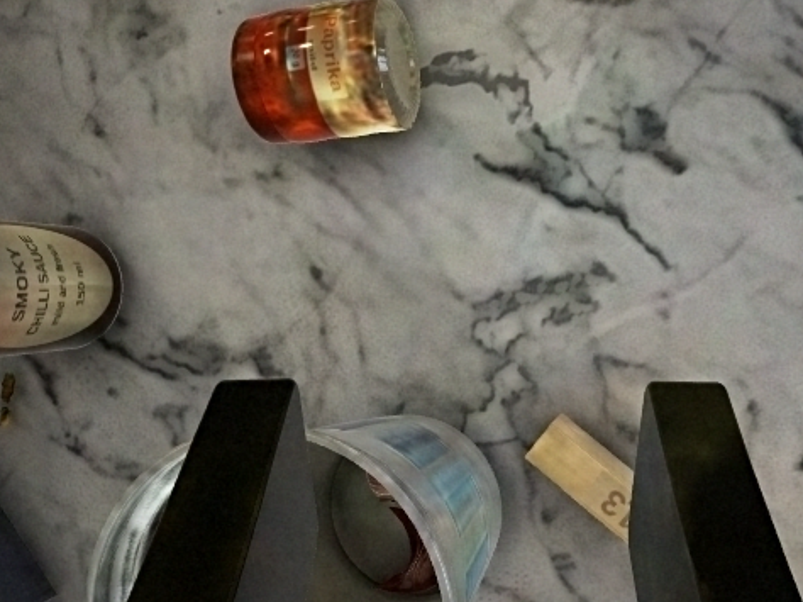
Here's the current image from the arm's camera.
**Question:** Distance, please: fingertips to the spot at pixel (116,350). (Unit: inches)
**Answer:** 12.1in

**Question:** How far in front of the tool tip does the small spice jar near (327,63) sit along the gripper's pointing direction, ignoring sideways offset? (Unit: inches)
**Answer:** 8.6in

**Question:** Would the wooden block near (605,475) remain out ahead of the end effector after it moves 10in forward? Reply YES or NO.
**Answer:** NO

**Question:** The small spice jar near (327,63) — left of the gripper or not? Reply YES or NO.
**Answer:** YES

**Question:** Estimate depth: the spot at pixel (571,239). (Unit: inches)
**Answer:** 12.6in

